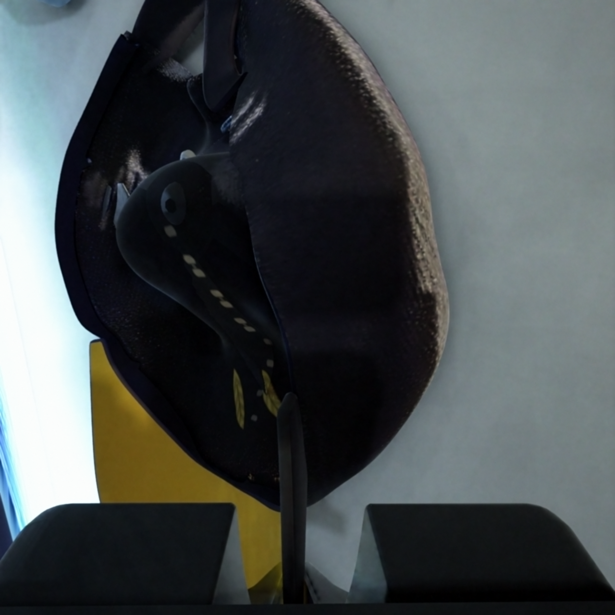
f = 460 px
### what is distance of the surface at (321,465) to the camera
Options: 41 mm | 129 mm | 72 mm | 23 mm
129 mm

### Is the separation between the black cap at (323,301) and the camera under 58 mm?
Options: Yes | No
No

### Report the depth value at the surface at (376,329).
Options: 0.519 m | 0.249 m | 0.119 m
0.119 m

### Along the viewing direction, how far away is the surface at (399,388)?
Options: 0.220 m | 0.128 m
0.128 m

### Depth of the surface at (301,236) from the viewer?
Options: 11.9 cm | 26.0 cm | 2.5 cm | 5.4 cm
11.9 cm

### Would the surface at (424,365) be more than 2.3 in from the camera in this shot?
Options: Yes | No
Yes

